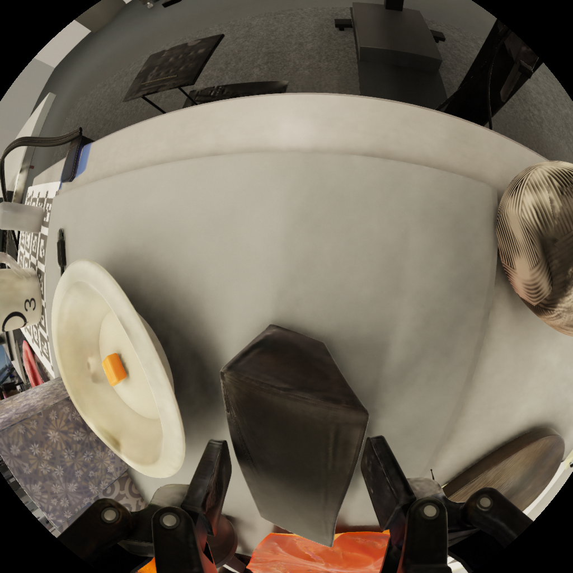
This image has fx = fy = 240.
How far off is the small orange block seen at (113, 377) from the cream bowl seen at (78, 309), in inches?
Approx. 2 in.

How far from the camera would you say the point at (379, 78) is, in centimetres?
Approx. 64 cm.

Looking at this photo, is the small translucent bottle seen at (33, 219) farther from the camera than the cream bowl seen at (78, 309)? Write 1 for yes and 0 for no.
1

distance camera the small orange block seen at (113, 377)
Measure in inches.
Approx. 5 in.

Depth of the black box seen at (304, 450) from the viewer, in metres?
Approx. 0.06 m.

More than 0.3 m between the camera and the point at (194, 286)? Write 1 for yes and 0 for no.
0

